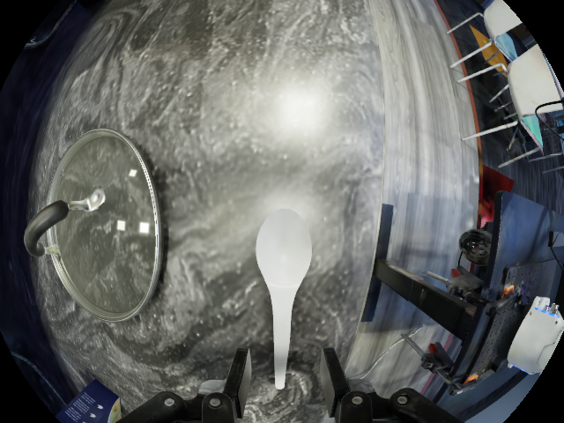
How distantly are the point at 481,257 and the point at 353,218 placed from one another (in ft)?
1.77

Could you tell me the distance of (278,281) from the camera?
12.9cm

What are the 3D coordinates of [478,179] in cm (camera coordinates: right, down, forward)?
(137.7, -22.5, 100.6)

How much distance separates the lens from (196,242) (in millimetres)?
133

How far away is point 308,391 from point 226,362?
7.6cm

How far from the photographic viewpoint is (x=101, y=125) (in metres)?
0.13

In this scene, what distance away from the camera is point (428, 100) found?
39.28 inches

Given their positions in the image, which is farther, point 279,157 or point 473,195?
point 473,195

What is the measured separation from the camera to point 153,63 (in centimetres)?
13.1

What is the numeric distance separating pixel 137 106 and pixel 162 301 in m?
0.16

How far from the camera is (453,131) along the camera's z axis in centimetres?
100.1

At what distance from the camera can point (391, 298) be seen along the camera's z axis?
1.01 m

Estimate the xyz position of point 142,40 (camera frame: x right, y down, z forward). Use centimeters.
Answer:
(-14.2, -17.4, 13.0)

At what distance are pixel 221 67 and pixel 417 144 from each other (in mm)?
1232

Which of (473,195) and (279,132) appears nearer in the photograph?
(279,132)

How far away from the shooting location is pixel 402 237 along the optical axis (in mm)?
1008
